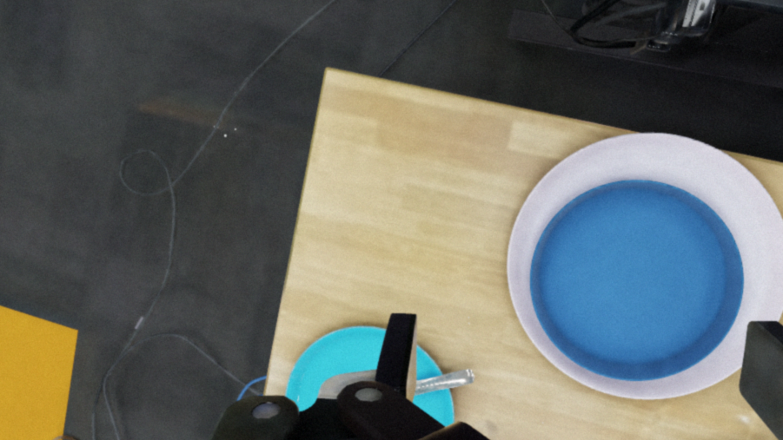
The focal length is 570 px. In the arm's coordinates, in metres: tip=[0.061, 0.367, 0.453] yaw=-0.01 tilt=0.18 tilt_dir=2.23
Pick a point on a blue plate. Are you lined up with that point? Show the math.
Blue plate: at (644, 246)
Going straight down, the gripper lands at: (536, 203)
Offset right in the image ≈ 0.099 m
Offset up in the image ≈ -0.039 m
Image right, in the arm's axes = (cos(yaw), sin(yaw)) = (cos(-0.01), sin(-0.01)) = (1.000, -0.010)
Image up, in the arm's axes = (-sin(yaw), cos(yaw)) = (0.010, 1.000)
Move = offset right × image right + offset up × image up = 0.099 × (1.000, -0.010) + (-0.039) × (0.010, 1.000) = (0.099, -0.040) m
Goal = tip + move = (0.061, 0.367) + (0.099, -0.040) = (0.160, 0.327) m
Distance to move = √(0.099² + (-0.040)²) = 0.107 m
Lined up (within 0.02 m)? 0.107 ≥ 0.02, so no
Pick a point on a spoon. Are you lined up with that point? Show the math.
Spoon: at (458, 376)
Going straight down, the gripper lands at: (536, 203)
Offset right in the image ≈ -0.071 m
Offset up in the image ≈ -0.169 m
Image right, in the arm's axes = (cos(yaw), sin(yaw)) = (cos(-0.01), sin(-0.01)) = (1.000, -0.010)
Image up, in the arm's axes = (-sin(yaw), cos(yaw)) = (0.010, 1.000)
Move = offset right × image right + offset up × image up = -0.071 × (1.000, -0.010) + (-0.169) × (0.010, 1.000) = (-0.073, -0.168) m
Goal = tip + move = (0.061, 0.367) + (-0.073, -0.168) = (-0.012, 0.199) m
Distance to move = √((-0.073)² + (-0.168)²) = 0.183 m
Lined up (within 0.02 m)? 0.183 ≥ 0.02, so no
